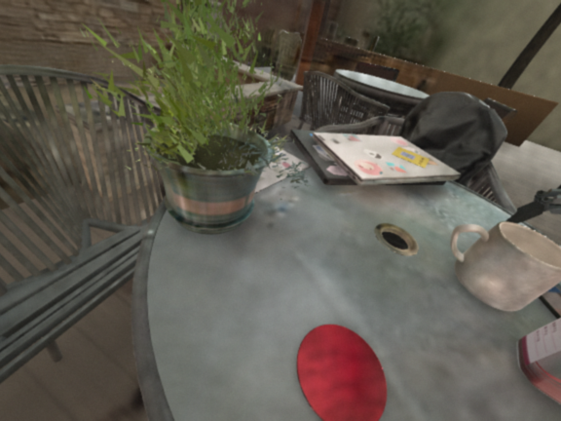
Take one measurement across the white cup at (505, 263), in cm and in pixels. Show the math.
Physical size ≈ 12.5 cm
Opposite edges: (483, 301), (527, 227)
Size in pixels = √((527 − 483)² + (301 − 227)²) = 86 px
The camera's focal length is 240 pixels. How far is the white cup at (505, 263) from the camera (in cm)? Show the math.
Distance from the camera = focal length × physical size ÷ size in pixels = 240 × 12.5 ÷ 86 = 34.9 cm
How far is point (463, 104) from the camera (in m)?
0.766
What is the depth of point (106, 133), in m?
0.592
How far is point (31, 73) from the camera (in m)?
0.480
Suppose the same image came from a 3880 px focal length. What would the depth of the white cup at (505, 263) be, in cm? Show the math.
Distance from the camera = focal length × physical size ÷ size in pixels = 3880 × 12.5 ÷ 86 = 564.0 cm
